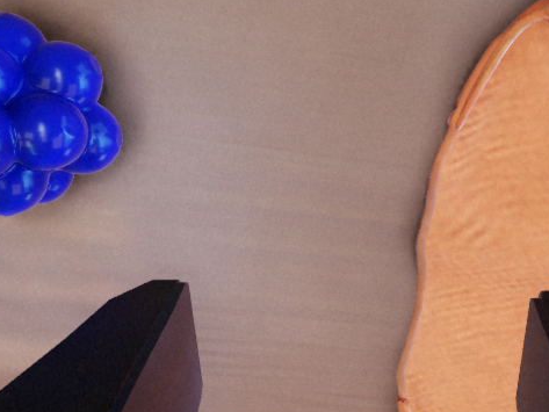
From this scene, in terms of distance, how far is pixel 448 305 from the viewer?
16.8 centimetres

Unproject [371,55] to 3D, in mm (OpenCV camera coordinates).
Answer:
(25, -37, 142)

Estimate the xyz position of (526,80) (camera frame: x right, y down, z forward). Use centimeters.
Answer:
(6.3, -3.1, 13.7)

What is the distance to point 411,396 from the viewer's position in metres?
0.183

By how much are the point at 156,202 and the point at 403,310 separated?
78 mm

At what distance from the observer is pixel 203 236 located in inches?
6.70

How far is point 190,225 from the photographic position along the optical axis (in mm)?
169

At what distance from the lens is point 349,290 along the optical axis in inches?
6.75

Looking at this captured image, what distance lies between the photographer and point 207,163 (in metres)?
0.160

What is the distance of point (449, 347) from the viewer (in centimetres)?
17.4

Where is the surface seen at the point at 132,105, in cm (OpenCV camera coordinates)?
(-3.5, -2.6, 15.6)

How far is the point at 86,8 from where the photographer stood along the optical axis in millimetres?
147

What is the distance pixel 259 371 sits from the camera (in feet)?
0.619
